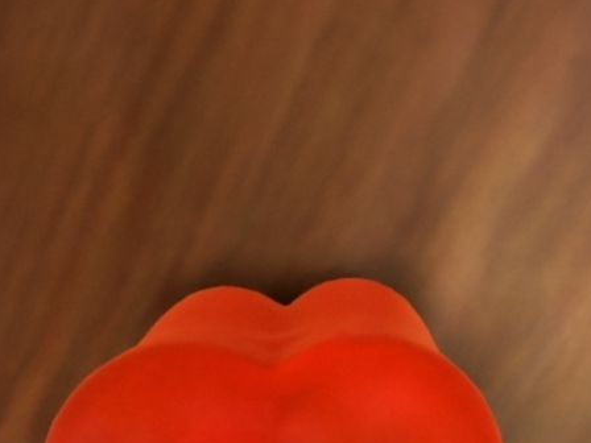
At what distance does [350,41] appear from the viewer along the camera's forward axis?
127mm

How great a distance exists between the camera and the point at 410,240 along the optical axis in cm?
13.1

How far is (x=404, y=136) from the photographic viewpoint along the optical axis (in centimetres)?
12.8

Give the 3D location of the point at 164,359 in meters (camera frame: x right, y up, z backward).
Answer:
(-0.012, -0.013, -0.083)

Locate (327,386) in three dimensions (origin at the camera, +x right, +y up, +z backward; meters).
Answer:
(0.003, -0.015, -0.080)

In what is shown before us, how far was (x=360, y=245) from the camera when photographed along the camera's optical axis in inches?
5.18

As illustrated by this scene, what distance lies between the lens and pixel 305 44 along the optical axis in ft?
0.417

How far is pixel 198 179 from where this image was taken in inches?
5.19

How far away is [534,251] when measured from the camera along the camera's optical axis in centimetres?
12.9

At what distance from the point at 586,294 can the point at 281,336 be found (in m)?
0.054

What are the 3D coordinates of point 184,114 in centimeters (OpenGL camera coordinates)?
(-1.5, 1.5, -13.0)

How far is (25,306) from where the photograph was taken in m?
0.137

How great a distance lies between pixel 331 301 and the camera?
110 mm
